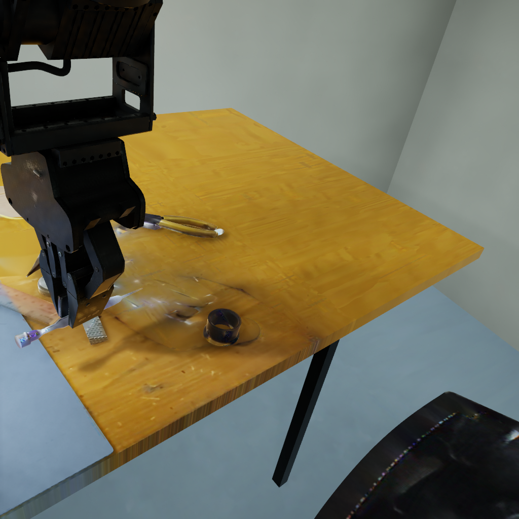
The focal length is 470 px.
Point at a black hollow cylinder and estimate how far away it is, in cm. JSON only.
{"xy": [216, 339], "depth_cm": 42.5}
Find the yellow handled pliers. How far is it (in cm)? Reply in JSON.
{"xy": [150, 222], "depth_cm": 55.8}
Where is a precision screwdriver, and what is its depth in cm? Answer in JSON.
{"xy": [26, 338], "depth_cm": 34.2}
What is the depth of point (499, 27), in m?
1.616
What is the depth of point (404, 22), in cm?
165.0
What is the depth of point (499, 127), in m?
1.682
